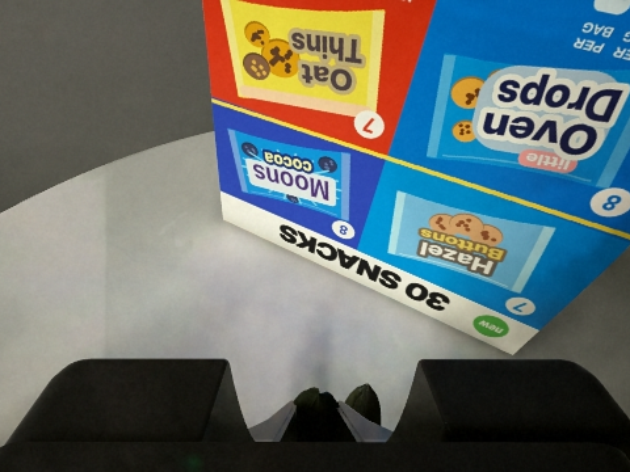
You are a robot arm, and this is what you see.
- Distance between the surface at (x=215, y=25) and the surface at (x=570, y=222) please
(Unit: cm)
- That's roughly 20.5 cm.
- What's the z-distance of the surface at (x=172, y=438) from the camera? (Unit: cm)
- Its depth is about 3.9 cm.
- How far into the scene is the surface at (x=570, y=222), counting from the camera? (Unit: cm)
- That's 20.8 cm.
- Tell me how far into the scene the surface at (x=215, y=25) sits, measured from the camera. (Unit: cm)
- Around 21.1 cm.
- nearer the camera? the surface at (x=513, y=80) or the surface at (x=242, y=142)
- That's the surface at (x=513, y=80).
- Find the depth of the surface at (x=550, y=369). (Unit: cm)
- 4.7 cm from the camera.
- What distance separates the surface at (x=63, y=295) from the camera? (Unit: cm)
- Depth: 27.0 cm.
